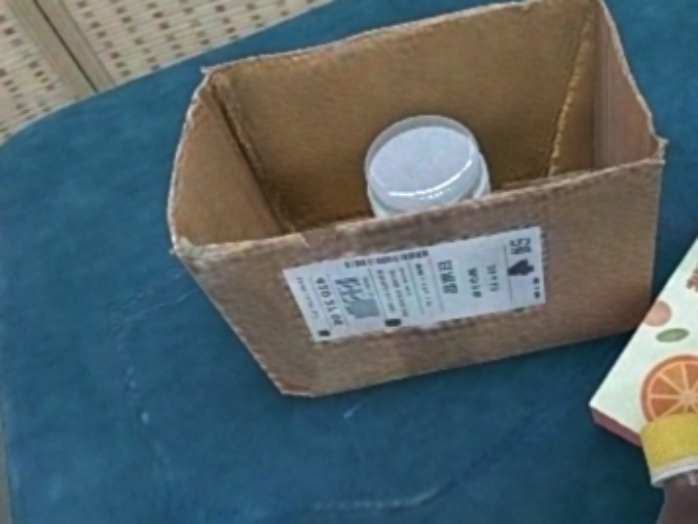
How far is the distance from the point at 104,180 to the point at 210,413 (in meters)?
0.235

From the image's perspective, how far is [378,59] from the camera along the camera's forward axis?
47.9 centimetres

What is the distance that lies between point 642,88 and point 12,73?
0.906 meters

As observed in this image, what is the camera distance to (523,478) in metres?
0.459

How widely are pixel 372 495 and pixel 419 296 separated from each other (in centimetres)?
11.7

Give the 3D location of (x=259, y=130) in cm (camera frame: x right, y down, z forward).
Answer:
(-5.2, -8.2, 51.9)

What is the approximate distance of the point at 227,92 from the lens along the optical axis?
49.1cm

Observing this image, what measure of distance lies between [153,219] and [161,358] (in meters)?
0.120

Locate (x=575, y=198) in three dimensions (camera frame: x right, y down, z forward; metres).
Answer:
(0.107, -0.030, 0.384)

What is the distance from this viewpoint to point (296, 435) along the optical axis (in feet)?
1.675

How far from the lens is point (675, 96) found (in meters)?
0.578

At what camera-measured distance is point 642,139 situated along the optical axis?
15.70 inches

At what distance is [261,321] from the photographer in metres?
0.453

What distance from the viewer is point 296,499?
488 millimetres
